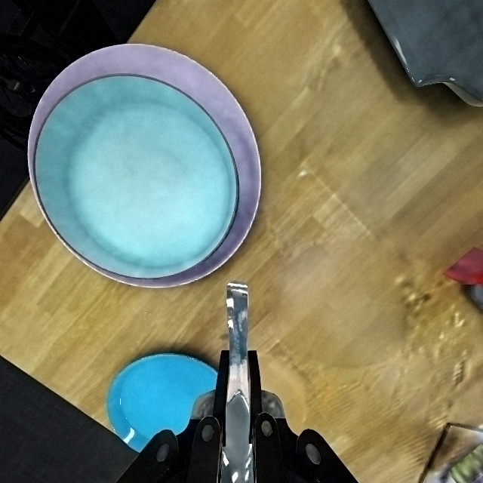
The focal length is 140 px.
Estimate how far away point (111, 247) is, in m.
0.159
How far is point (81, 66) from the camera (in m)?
0.138
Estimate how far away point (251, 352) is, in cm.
10.8
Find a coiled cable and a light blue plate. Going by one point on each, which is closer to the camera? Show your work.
Coiled cable: at (43, 47), depth ≈ 19.8 cm
Light blue plate: at (127, 162), depth ≈ 14.8 cm
Depths: 14.8 < 19.8
Answer: light blue plate
